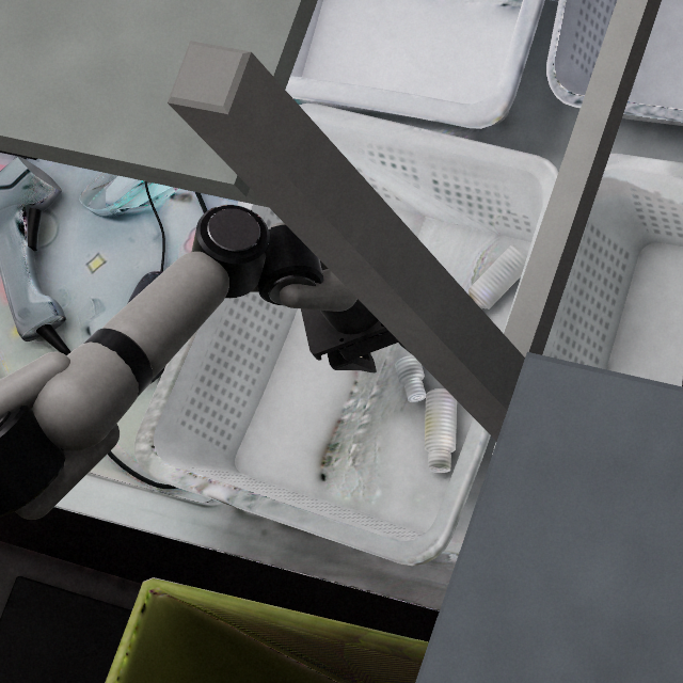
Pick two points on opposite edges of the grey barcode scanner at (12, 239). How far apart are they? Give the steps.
Physical size ≈ 16.9 cm
Endpoints: (8, 163), (18, 334)
Apparent size = √((18 - 8)² + (334 - 163)²) = 171 px
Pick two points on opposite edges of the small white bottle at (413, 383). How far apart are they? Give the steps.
Physical size ≈ 4.3 cm
Endpoints: (404, 356), (419, 401)
Apparent size = √((419 - 404)² + (401 - 356)²) = 47 px
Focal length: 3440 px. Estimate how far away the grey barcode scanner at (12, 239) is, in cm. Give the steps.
Depth = focal length · physical size / apparent size = 3440 · 16.9 / 171 = 340.0 cm
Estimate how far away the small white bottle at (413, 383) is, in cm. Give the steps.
Depth = focal length · physical size / apparent size = 3440 · 4.3 / 47 = 314.7 cm
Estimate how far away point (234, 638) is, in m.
3.313
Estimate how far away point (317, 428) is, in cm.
321.2
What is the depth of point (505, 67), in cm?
314.6
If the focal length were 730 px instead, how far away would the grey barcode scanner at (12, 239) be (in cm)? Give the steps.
Depth = focal length · physical size / apparent size = 730 · 16.9 / 171 = 72.1 cm
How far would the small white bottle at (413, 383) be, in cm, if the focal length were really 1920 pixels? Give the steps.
Depth = focal length · physical size / apparent size = 1920 · 4.3 / 47 = 175.7 cm
